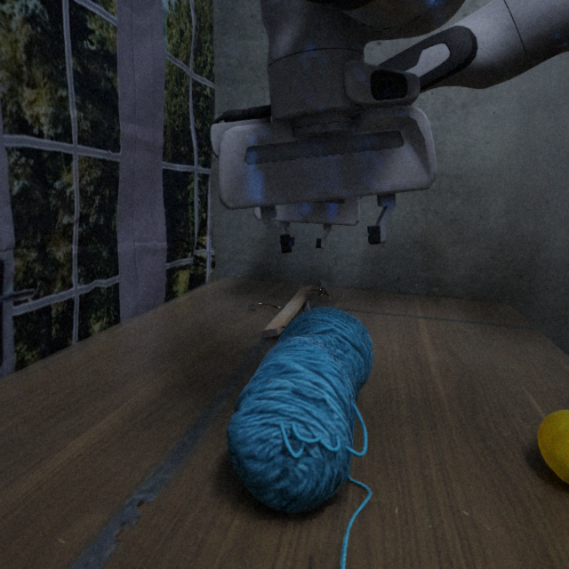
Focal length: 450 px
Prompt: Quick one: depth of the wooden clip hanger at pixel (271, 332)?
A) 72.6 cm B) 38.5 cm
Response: A

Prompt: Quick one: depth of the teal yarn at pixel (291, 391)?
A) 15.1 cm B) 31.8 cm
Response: B

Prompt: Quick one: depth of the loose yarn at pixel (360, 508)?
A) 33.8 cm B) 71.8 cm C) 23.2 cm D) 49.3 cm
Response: A

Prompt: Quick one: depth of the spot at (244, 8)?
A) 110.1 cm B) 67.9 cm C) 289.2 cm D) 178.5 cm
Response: A

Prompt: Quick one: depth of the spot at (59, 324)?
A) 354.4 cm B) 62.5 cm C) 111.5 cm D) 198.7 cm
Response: B

